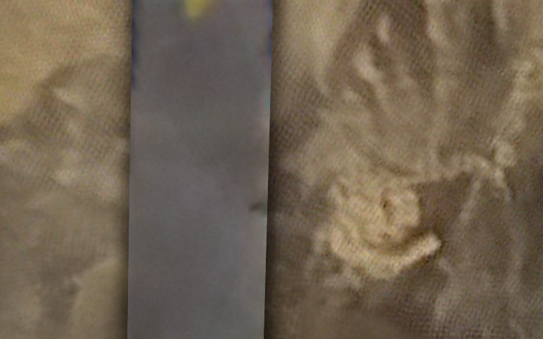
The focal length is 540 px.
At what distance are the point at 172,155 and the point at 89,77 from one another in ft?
0.10

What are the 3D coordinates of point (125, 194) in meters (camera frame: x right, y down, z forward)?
(-0.039, 0.007, 0.145)

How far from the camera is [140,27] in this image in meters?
0.14

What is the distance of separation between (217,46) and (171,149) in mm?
29

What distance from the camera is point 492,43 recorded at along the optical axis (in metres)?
0.15

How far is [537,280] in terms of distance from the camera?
0.15m

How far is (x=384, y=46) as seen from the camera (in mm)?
147

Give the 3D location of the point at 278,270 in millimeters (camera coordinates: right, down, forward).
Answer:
(2, 28, 150)

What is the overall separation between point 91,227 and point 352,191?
0.236 ft

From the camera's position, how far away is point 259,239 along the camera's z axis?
143 mm

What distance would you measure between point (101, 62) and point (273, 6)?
0.05 m

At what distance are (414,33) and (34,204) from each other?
11.3 cm

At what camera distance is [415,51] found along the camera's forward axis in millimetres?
148

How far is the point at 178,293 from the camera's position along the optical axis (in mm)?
142

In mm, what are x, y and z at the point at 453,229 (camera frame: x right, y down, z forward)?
(52, 17, 152)

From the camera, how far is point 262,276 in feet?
0.47

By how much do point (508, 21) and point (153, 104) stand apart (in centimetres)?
9.9

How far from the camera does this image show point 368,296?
15.2 centimetres
